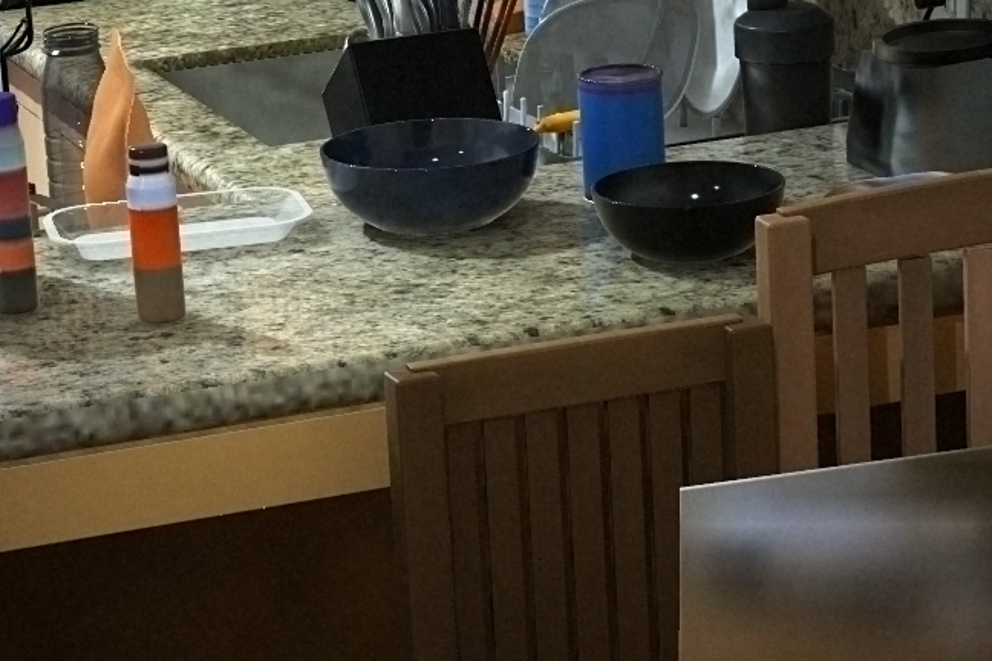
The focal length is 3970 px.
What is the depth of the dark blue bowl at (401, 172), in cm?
335.3
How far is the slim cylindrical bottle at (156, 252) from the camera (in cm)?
313.7
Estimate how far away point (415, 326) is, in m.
3.068
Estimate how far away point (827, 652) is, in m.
2.533
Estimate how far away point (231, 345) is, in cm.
304.9
